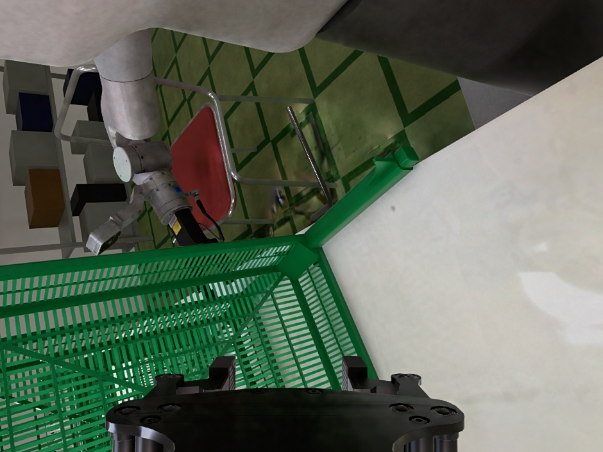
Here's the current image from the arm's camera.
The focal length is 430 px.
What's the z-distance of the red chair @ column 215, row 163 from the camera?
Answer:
138 cm
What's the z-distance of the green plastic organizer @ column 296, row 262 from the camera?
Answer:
54 cm
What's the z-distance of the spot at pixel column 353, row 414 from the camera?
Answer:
11 cm
